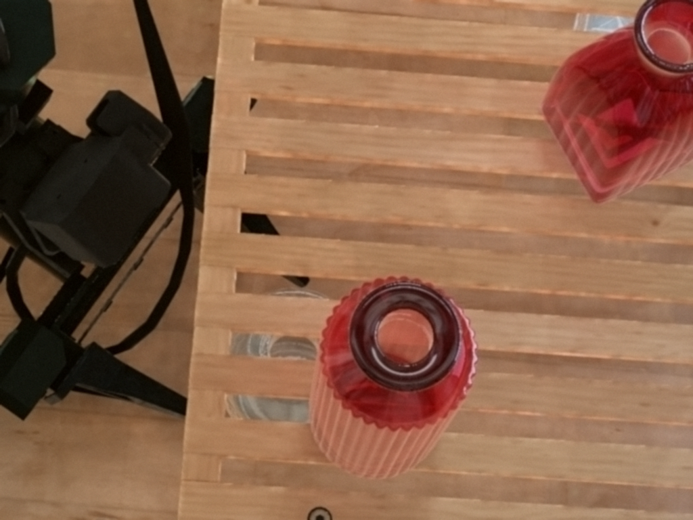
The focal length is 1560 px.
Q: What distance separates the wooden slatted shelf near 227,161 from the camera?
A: approximately 657mm
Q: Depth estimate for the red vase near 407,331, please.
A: approximately 586mm
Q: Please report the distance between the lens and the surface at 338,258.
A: approximately 648mm
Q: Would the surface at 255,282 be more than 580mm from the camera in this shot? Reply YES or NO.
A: YES
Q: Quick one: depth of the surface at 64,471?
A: approximately 783mm
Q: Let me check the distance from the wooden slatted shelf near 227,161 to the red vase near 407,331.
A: approximately 122mm
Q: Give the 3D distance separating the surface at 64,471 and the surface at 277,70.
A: approximately 246mm
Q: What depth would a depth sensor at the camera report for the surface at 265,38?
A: approximately 674mm
